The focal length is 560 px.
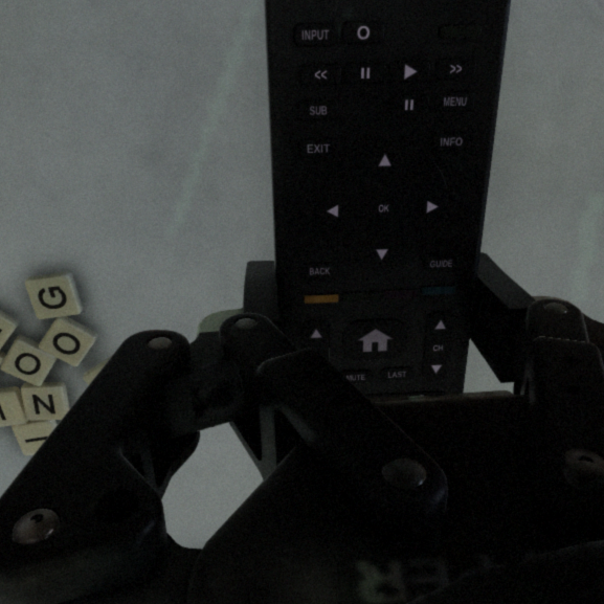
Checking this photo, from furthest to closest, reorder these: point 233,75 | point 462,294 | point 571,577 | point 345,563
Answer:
point 233,75
point 462,294
point 345,563
point 571,577

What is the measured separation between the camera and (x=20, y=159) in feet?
0.72

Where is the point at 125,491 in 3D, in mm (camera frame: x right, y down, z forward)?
(-25, 27, 79)

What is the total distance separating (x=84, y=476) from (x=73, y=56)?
0.18 meters

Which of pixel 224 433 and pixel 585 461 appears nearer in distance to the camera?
pixel 585 461

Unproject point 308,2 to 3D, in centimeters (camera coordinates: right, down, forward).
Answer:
(0.1, -6.4, 11.8)

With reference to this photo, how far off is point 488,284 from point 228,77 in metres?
0.13

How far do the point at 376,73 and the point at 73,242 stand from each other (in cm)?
16.0

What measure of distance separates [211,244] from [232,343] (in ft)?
0.43

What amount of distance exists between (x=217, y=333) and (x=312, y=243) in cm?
3.4

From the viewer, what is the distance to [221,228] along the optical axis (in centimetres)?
23.8

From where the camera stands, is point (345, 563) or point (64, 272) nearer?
point (345, 563)

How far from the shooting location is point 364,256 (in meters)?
0.14

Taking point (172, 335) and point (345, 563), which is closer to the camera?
point (345, 563)

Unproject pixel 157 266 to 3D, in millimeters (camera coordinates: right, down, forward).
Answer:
(-63, -16, 243)

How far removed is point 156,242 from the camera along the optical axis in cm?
23.8

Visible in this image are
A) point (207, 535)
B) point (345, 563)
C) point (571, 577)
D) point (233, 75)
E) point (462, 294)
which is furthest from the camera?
point (207, 535)

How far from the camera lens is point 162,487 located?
112 millimetres

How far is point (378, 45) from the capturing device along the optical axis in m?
0.12

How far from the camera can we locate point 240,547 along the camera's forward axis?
0.07 meters

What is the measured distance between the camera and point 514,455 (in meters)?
0.09

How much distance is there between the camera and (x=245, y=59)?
0.21 m
